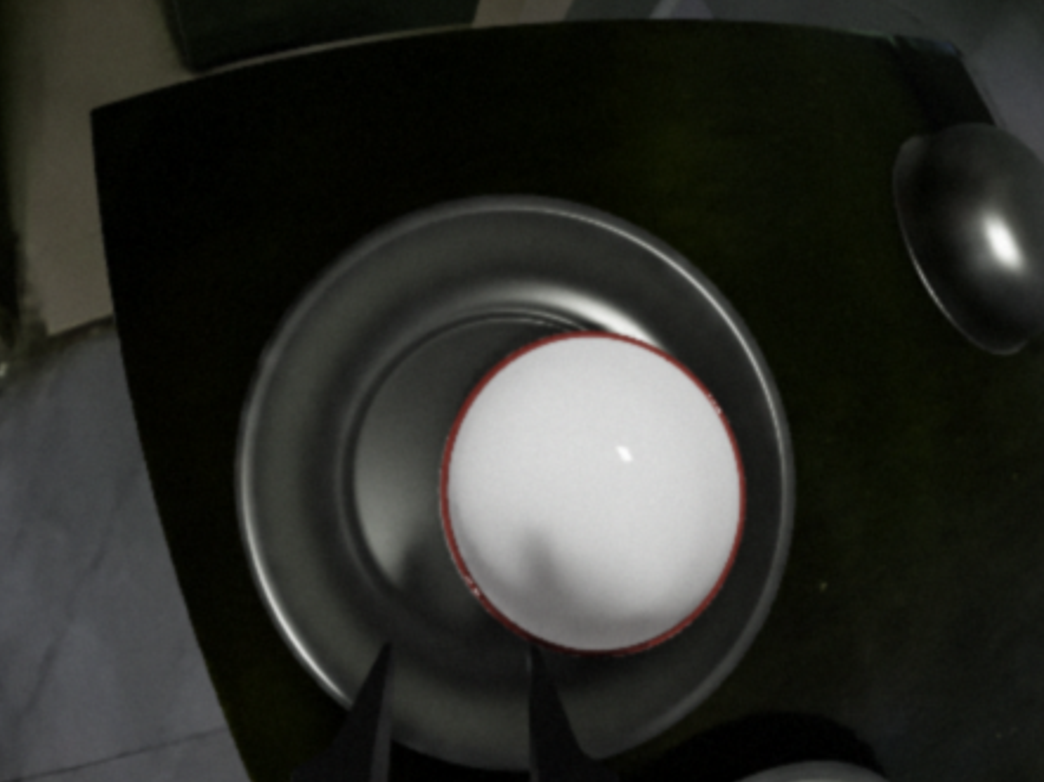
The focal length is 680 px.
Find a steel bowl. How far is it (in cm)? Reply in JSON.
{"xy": [1007, 253], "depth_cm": 23.2}
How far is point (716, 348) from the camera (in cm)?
21.1
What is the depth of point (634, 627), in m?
0.182
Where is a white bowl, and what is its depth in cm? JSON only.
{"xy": [634, 452], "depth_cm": 20.8}
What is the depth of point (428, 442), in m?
0.207
